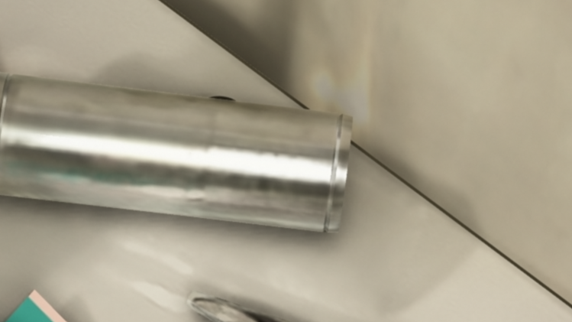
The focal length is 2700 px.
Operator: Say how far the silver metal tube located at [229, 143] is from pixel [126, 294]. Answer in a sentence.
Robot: distance from the silver metal tube located at [229, 143] to pixel [126, 294] is roughly 35mm
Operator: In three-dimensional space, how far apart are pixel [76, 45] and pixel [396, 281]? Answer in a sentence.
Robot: The Euclidean distance from pixel [76, 45] to pixel [396, 281] measures 86mm.
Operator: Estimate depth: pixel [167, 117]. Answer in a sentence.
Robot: From the viewpoint of this photo, pixel [167, 117] is 519mm away.
